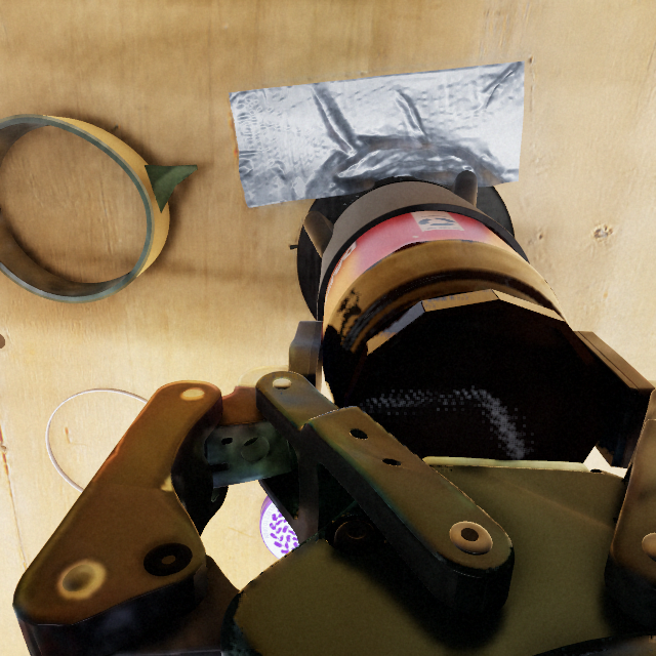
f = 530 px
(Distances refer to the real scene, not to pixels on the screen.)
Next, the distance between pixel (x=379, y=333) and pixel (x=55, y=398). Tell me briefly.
Pixel (x=379, y=333) and pixel (x=55, y=398) sit about 23.8 centimetres from each other.
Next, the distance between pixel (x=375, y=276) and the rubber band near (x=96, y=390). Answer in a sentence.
Pixel (x=375, y=276) and the rubber band near (x=96, y=390) sit about 20.7 centimetres from each other.
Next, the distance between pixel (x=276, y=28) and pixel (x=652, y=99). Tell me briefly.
Pixel (x=276, y=28) and pixel (x=652, y=99) sit about 16.0 centimetres from each other.
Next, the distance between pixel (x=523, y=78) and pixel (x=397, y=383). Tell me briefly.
Pixel (x=523, y=78) and pixel (x=397, y=383) sit about 16.4 centimetres from each other.
